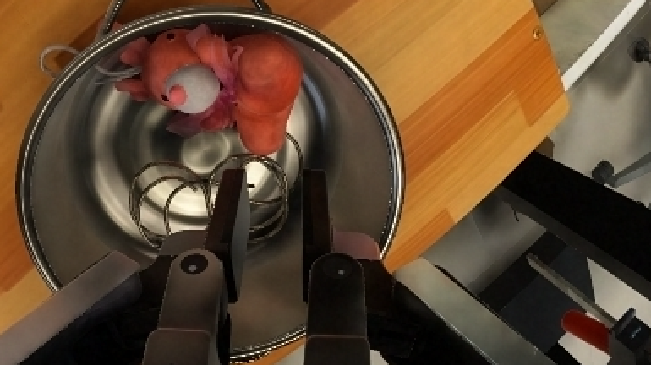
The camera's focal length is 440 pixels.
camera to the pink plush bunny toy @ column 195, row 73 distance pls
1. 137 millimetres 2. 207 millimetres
1
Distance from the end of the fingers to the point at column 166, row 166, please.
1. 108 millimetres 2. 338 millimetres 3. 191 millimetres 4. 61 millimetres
4
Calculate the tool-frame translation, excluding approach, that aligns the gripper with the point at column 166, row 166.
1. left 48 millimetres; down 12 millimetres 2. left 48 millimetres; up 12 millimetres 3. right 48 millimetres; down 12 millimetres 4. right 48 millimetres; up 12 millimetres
1
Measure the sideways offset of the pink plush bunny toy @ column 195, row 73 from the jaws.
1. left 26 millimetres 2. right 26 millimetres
1
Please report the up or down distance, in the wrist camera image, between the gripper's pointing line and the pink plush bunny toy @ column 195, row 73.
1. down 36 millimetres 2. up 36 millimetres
2
